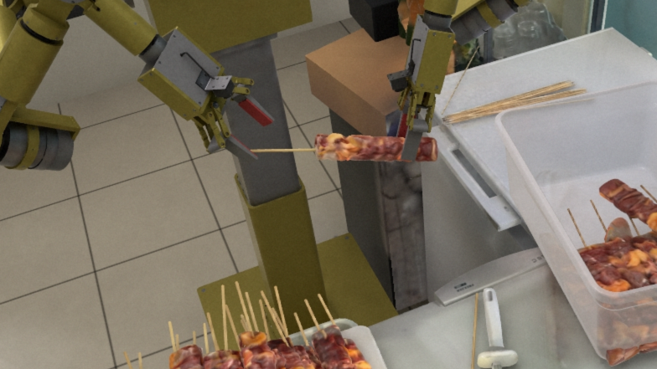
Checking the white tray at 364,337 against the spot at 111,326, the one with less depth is the white tray at 364,337.
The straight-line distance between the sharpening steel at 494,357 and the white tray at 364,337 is 0.20 m.
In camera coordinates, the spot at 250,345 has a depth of 1.16 m.
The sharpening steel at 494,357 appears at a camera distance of 1.20 m.
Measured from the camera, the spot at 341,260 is 2.39 m away.
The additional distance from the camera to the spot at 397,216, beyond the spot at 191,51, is 1.10 m.
